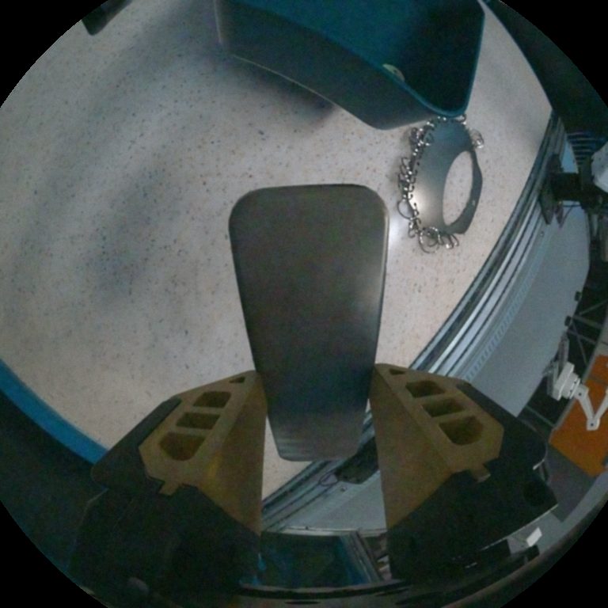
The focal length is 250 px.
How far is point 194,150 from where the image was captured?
0.538ft

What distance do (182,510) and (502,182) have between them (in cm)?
44.3

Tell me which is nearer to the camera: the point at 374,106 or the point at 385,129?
the point at 374,106

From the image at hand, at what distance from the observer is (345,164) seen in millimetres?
200

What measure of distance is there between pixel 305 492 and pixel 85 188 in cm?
48.3

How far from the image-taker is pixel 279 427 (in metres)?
0.102

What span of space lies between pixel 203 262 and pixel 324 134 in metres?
0.154

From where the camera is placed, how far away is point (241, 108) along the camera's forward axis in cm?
16.2

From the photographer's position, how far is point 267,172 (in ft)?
0.609

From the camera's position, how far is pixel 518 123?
23.7cm

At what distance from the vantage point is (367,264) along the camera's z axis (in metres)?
0.066

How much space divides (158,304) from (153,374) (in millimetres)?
74

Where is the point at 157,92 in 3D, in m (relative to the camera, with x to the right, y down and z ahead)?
(-0.129, -0.186, 0.134)

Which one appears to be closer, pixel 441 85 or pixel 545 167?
pixel 441 85

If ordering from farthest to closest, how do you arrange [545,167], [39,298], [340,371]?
[545,167] > [39,298] > [340,371]

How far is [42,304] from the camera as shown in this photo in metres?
0.153

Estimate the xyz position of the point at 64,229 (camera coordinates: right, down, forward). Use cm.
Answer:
(-21.9, -6.8, 14.5)
